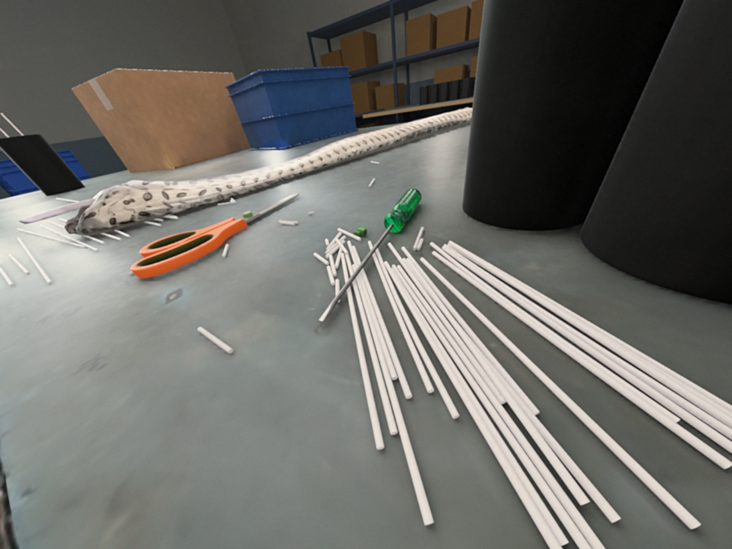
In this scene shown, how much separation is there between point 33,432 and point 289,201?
0.276 m

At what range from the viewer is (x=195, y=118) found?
88.6 centimetres

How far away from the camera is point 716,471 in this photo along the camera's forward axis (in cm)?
6.1

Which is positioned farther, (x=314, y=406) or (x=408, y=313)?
(x=408, y=313)

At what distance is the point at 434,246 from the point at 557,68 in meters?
0.109

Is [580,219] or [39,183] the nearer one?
[580,219]

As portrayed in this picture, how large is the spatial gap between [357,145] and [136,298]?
17.55 inches

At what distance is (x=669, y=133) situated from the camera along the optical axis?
95 millimetres

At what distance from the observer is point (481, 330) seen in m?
0.106

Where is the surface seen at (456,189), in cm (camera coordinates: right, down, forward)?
(10.3, -9.7, 26.1)

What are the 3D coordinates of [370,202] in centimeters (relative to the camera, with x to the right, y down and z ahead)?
(0.6, -8.4, 26.6)

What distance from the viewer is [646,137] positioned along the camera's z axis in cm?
10.4

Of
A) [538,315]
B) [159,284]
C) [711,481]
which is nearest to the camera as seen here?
[711,481]

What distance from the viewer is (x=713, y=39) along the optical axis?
81mm

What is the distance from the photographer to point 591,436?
71mm

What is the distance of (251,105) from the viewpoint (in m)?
0.840

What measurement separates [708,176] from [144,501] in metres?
0.230
